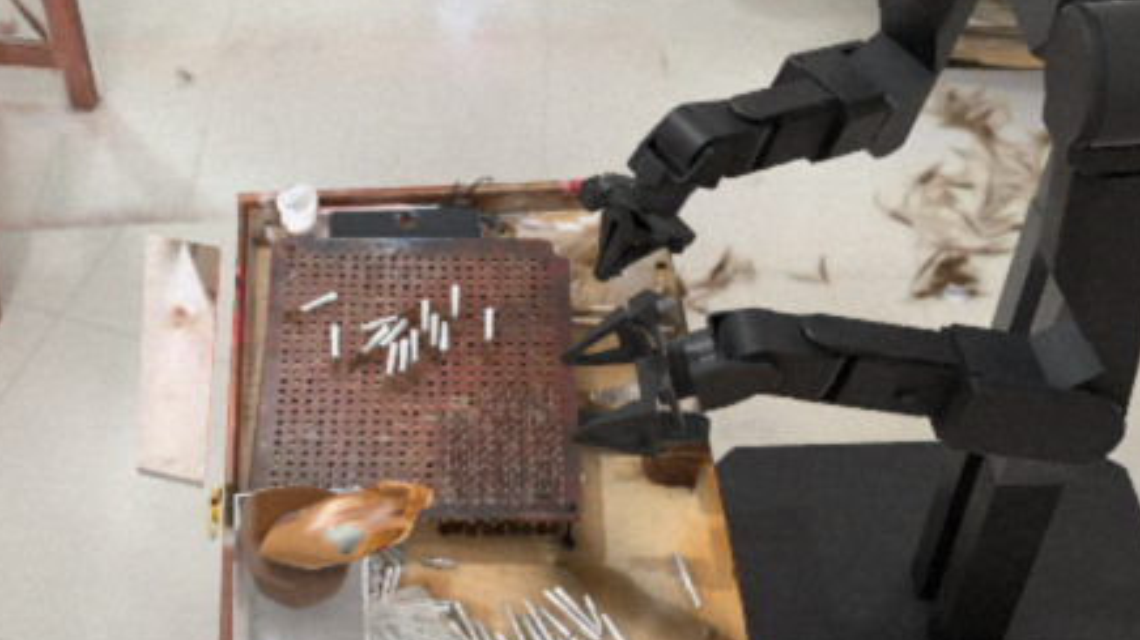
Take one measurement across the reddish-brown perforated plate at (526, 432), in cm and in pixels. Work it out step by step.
True span ≈ 32.6 cm
Edge pixels: (262, 365), (575, 395)
Apparent span = sqrt((575 - 262)^2 + (395 - 365)^2) = 314 px
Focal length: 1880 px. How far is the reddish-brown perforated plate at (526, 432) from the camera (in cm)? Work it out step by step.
Distance from the camera = focal length * true span / apparent span = 1880 * 32.6 / 314 = 195.2 cm
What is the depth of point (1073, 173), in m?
1.62
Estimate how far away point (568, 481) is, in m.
1.84
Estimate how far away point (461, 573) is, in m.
1.84
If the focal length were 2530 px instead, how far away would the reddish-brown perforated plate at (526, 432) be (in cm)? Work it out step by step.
Distance from the camera = focal length * true span / apparent span = 2530 * 32.6 / 314 = 262.7 cm
